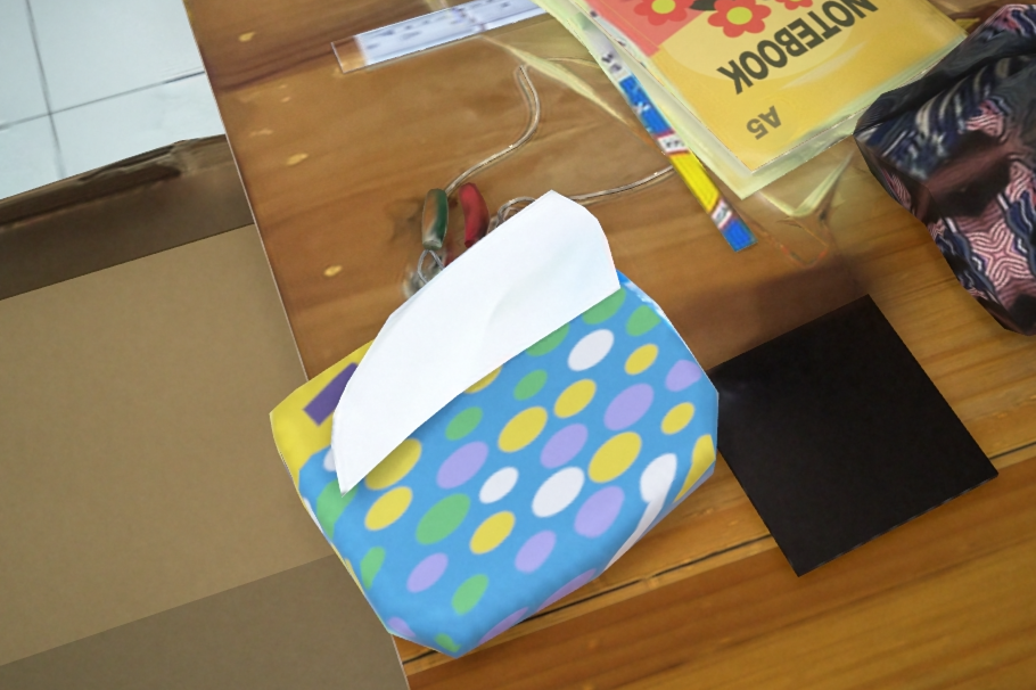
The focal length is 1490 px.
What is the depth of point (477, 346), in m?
0.708
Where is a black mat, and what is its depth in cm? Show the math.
Pixel: (822, 428)
Endpoints: (792, 330), (892, 529)
Span in pixels = sqrt((892 - 792)^2 + (529 - 330)^2) = 223 px
True span ≈ 11.2 cm
Distance = focal length * true span / span in pixels = 1490 * 11.2 / 223 = 74.8 cm
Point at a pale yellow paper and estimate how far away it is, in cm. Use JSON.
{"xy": [761, 178], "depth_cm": 79.9}
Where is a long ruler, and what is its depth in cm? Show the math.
Pixel: (449, 25)
Endpoints: (337, 57), (530, 1)
Span in pixels = sqrt((530 - 337)^2 + (57 - 1)^2) = 201 px
True span ≈ 11.9 cm
Distance = focal length * true span / span in pixels = 1490 * 11.9 / 201 = 88.2 cm
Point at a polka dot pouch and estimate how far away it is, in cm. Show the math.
Pixel: (498, 412)
Endpoints: (336, 553), (666, 316)
Span in pixels = sqrt((666 - 336)^2 + (553 - 316)^2) = 406 px
True span ≈ 19.3 cm
Distance = focal length * true span / span in pixels = 1490 * 19.3 / 406 = 70.8 cm
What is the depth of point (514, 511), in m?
0.665
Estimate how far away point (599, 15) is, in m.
0.856
